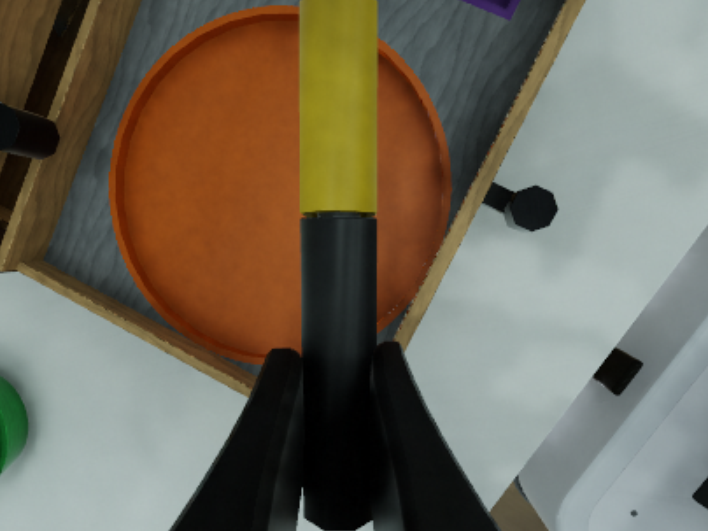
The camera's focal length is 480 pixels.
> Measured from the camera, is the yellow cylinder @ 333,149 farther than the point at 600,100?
No
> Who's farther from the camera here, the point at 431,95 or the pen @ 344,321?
It's the point at 431,95.
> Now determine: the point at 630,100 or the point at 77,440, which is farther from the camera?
The point at 77,440 sits farther back.
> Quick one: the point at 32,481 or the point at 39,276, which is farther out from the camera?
The point at 32,481 is further.
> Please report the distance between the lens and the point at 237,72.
I'd say 191 mm.
